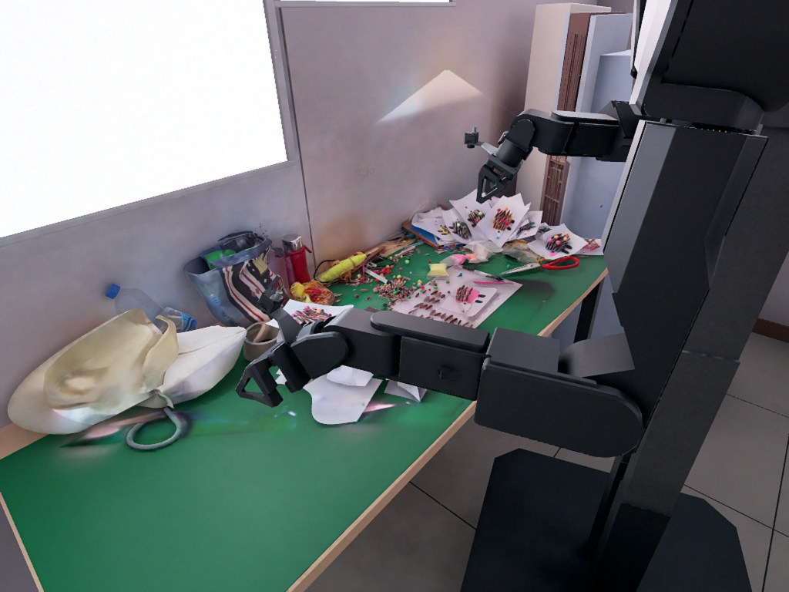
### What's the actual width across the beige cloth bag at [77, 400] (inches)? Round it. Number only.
7

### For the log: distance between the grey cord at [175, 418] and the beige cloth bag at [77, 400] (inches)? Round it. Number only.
7

